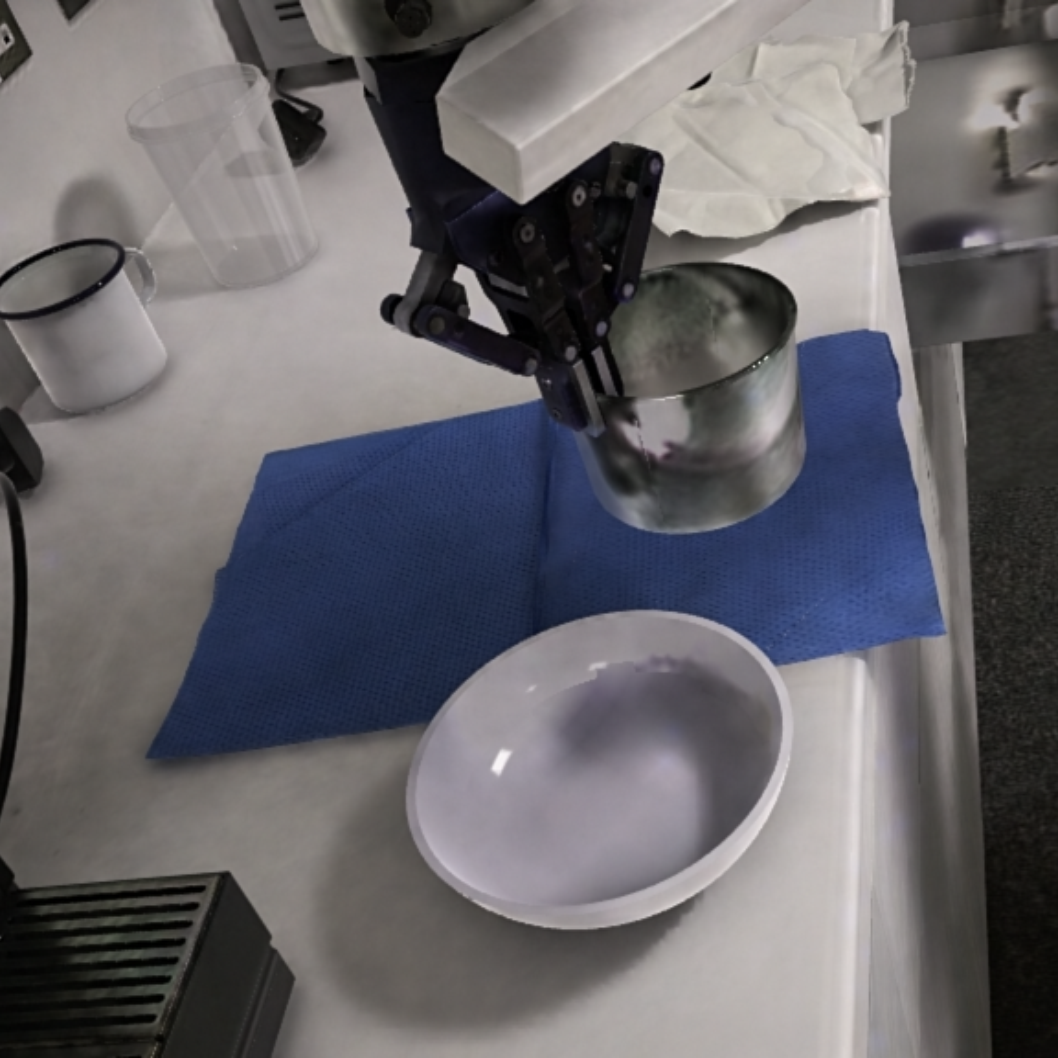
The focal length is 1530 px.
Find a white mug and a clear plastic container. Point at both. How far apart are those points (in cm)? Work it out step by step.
White mug: at (120, 355), depth ≈ 99.2 cm
Clear plastic container: at (228, 146), depth ≈ 102.8 cm
Offset across the image ≈ 15.7 cm
Depth offset = 102.8 - 99.2 = 3.6 cm
Distance = √(offset across the image² + depth offset²) = √(15.7² + 3.6²) = 16.1 cm
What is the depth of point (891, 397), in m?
0.820
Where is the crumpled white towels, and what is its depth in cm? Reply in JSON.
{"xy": [765, 179], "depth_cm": 101.5}
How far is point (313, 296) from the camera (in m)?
1.065
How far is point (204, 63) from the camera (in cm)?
131.9
